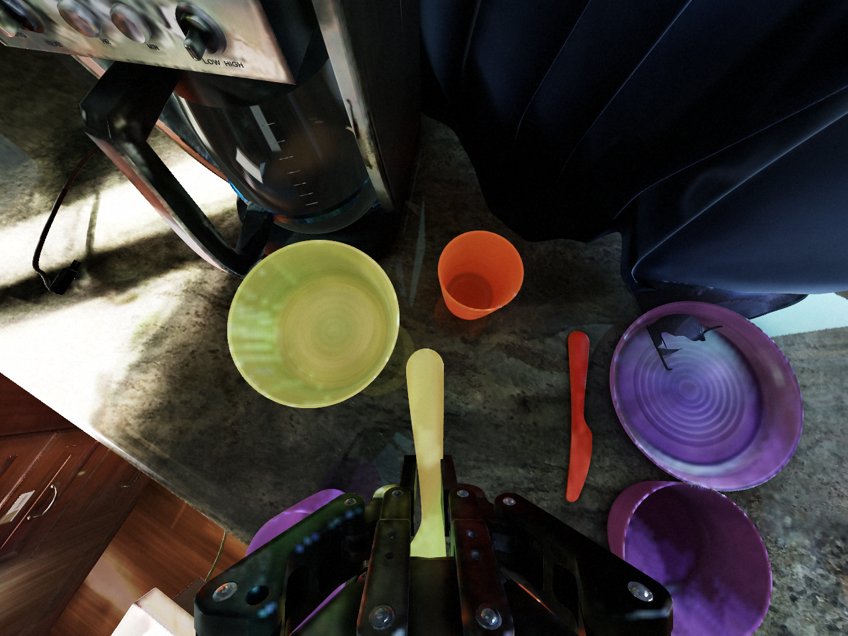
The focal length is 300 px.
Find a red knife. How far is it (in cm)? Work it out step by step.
Location: (580, 436)
Opposite edges: (578, 496), (581, 331)
Size in the image = sqrt((581 - 578)^2 + (496 - 331)^2) = 165 px
True size ≈ 16.8 cm
Depth = focal length * true size / size in the image = 300 * 16.8 / 165 = 30.5 cm
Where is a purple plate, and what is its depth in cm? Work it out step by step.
Location: (732, 378)
Opposite edges: (646, 457), (768, 335)
Size in the image = sqrt((768 - 646)^2 + (457 - 335)^2) = 173 px
True size ≈ 18.2 cm
Depth = focal length * true size / size in the image = 300 * 18.2 / 173 = 31.6 cm
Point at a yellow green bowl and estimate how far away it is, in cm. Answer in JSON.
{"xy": [339, 307], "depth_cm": 25.8}
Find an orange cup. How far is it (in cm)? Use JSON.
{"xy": [478, 258], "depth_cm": 31.6}
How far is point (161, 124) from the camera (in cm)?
24.1
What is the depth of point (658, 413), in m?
0.32
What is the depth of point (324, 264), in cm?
24.5
